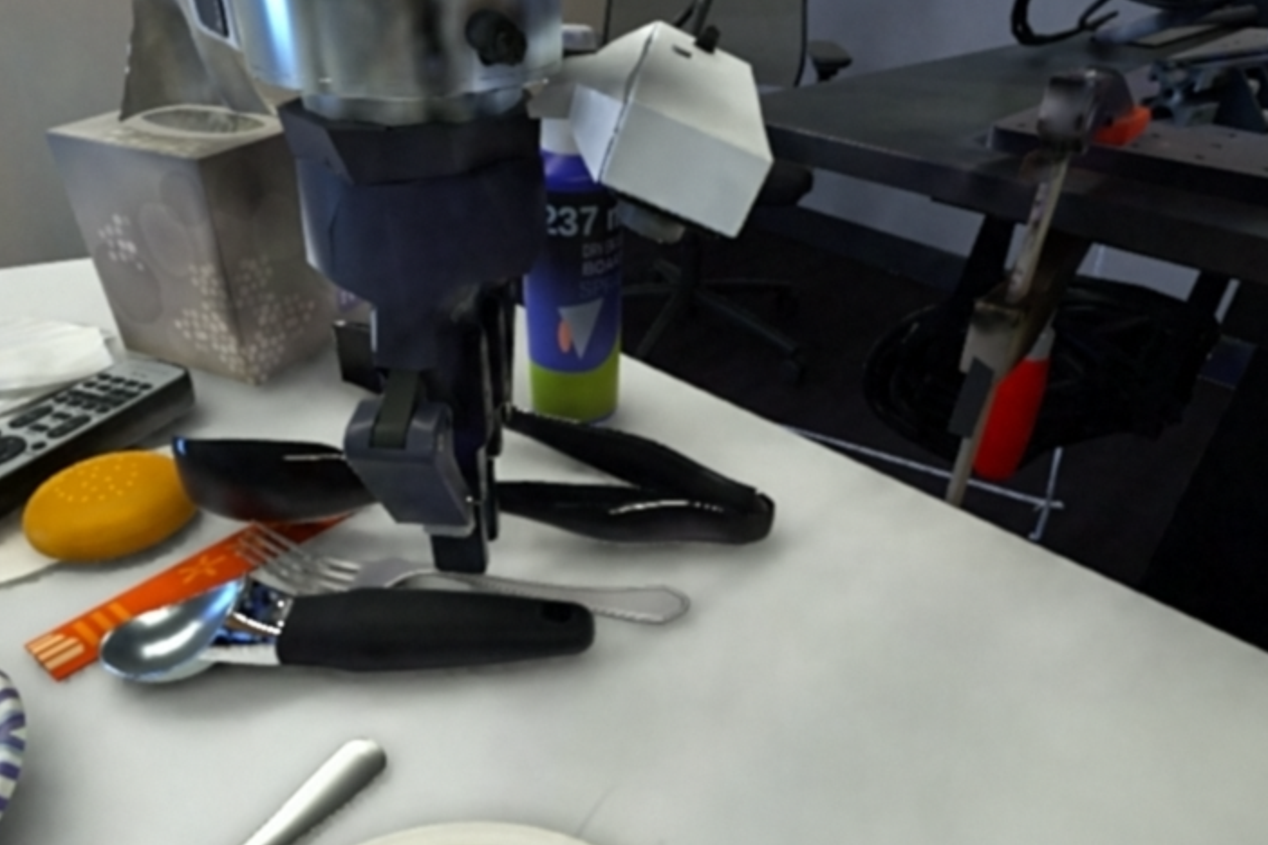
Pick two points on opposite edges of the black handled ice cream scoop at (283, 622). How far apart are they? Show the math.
True size ≈ 18.5 cm
Endpoints: (110, 630), (590, 610)
Size in pixels = √((590 − 110)² + (630 − 610)²) = 480 px
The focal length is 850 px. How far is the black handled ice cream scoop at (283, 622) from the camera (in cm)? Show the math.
Depth = focal length × true size / size in pixels = 850 × 18.5 / 480 = 32.8 cm
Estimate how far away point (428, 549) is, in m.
0.387
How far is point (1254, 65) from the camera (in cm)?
39.3
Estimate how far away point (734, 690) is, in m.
0.324
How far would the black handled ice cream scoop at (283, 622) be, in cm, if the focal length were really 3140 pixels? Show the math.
Depth = focal length × true size / size in pixels = 3140 × 18.5 / 480 = 121.0 cm
